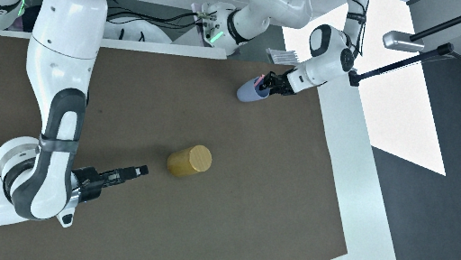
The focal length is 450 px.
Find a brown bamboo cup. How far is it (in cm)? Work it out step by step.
Location: (200, 162)
Edge pixels: (186, 149), (192, 174)
Size in pixels = √((192 - 186)² + (174 - 149)²) = 26 px
True size ≈ 7.7 cm
Depth = focal length · true size / size in pixels = 450 · 7.7 / 26 = 133.3 cm
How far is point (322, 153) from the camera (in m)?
1.898
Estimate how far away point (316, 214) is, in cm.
179.9
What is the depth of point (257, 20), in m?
1.573
